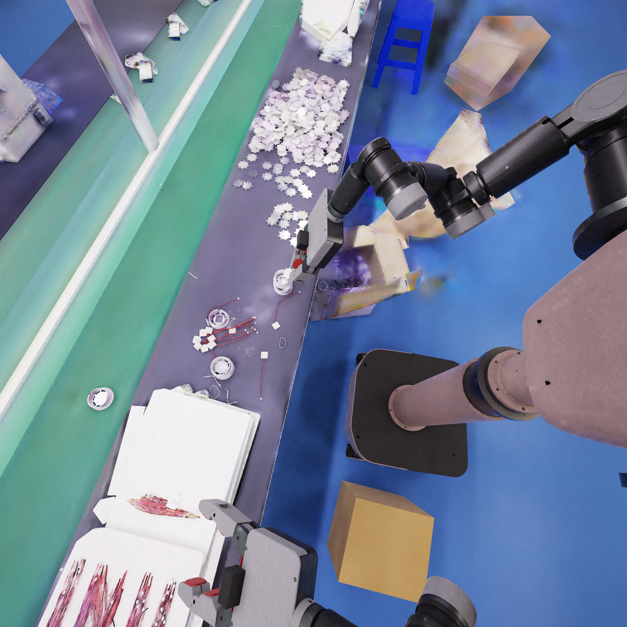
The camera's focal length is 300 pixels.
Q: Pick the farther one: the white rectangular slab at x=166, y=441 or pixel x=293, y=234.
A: pixel x=293, y=234
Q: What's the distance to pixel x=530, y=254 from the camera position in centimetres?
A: 193.9 centimetres
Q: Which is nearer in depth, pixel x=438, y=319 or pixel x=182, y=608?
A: pixel x=182, y=608
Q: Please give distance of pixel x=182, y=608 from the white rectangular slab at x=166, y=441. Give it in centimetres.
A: 31.4 centimetres
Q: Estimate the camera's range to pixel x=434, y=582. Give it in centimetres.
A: 36.8 centimetres
